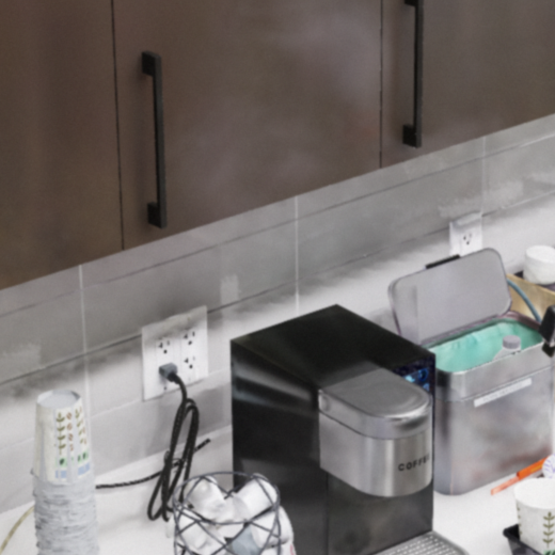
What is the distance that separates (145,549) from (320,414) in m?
0.41

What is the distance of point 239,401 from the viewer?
3312 millimetres

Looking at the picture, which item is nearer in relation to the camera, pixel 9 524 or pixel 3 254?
pixel 3 254

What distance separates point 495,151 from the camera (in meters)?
3.74

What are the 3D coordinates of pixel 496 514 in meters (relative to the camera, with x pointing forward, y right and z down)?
(3.470, 0.335, 0.363)

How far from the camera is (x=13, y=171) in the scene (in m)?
2.71

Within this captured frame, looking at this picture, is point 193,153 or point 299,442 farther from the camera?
point 299,442

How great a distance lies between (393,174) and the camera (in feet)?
11.81

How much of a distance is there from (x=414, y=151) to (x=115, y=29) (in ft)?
1.87

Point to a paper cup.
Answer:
[551, 519]

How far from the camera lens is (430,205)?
3678mm

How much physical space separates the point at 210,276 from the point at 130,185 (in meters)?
0.59

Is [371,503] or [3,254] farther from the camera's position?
[371,503]

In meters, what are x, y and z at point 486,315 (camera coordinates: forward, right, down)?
(3.607, 0.331, 0.060)

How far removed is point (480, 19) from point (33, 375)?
808mm

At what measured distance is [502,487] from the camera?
139.22 inches

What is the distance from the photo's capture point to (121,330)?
333.0 cm

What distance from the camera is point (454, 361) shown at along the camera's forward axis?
3.62 m

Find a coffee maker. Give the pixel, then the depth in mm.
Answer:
(296, 386), 3180 mm
